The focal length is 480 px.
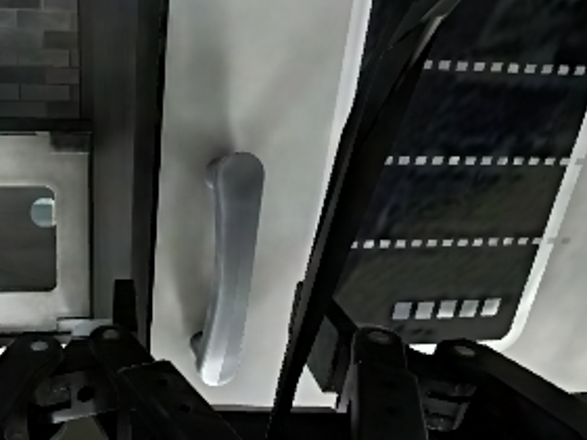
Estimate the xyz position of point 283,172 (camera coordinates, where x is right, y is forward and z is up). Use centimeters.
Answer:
(-1.0, 22.4, 1.9)

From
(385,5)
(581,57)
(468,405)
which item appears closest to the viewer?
(468,405)

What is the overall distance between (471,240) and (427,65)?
8.8cm

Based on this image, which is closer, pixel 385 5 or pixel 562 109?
pixel 385 5

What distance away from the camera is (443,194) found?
26.6 centimetres

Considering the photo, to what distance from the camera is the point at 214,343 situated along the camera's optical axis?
19.4cm

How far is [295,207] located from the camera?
0.231m

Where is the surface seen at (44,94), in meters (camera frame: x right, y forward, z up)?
(-0.223, 0.403, 0.116)

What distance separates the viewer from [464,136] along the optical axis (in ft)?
0.862

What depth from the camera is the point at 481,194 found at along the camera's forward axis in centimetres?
27.6

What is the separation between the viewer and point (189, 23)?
192mm

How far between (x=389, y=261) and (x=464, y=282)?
0.152 ft

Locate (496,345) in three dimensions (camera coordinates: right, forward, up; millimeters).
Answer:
(99, 307, -73)

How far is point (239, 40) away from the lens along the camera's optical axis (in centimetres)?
20.3

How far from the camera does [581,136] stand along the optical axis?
0.293m

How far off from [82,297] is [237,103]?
0.215m

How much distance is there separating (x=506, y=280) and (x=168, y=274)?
0.178 m

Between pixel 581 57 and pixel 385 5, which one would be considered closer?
pixel 385 5

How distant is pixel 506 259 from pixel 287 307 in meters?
0.116

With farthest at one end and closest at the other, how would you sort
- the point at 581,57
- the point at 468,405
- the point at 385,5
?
the point at 581,57 → the point at 385,5 → the point at 468,405

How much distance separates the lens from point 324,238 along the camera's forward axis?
3.59 inches

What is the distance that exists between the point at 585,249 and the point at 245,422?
0.265m
